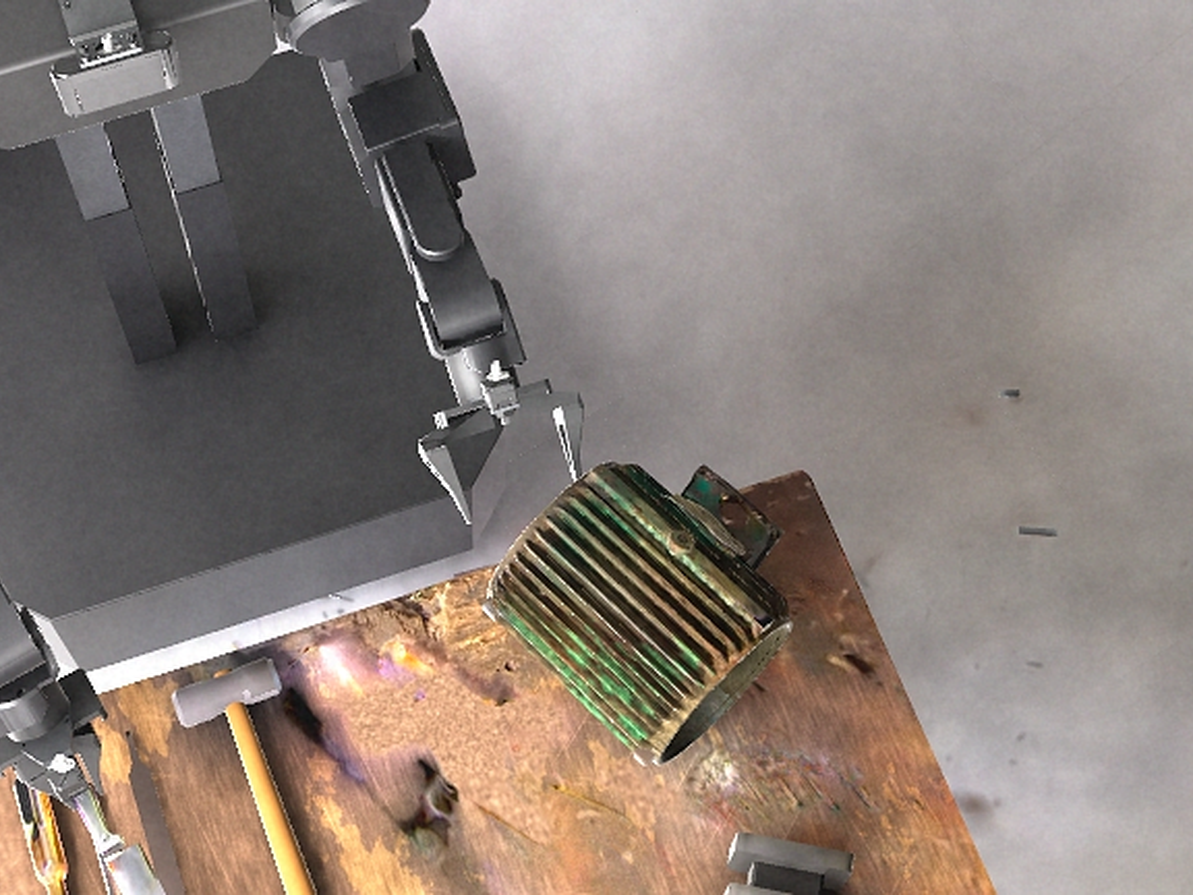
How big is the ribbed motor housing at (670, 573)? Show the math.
Actual size ≈ 23.3 cm
Opposite edges: (563, 685), (743, 497)
Apparent size = √((743 - 563)² + (685 - 497)²) = 260 px
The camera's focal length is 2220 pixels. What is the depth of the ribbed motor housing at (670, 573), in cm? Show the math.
Depth = focal length · actual size / apparent size = 2220 · 23.3 / 260 = 198.9 cm
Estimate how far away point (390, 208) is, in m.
2.043
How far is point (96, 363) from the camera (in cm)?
252.3
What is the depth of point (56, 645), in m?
2.518
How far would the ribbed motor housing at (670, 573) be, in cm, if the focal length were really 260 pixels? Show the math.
Depth = focal length · actual size / apparent size = 260 · 23.3 / 260 = 23.3 cm
